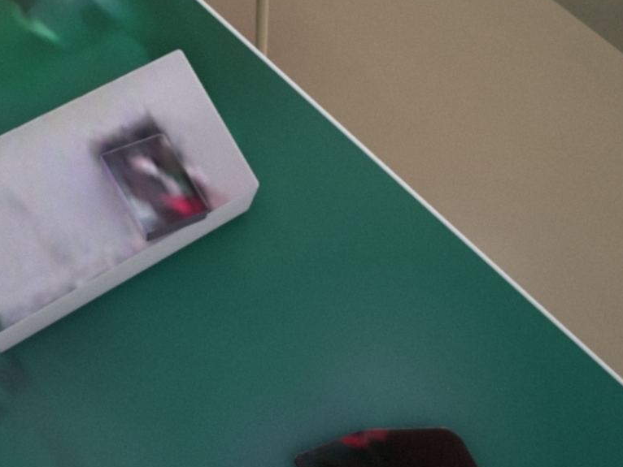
Grasp planning: width of the small dark rectangle?
[a] 4.6 cm [b] 3.0 cm
[a]

So how far away from us is the small dark rectangle in this picture?
[a] 215.1 cm [b] 434.4 cm [c] 52.8 cm [d] 106.5 cm
[c]

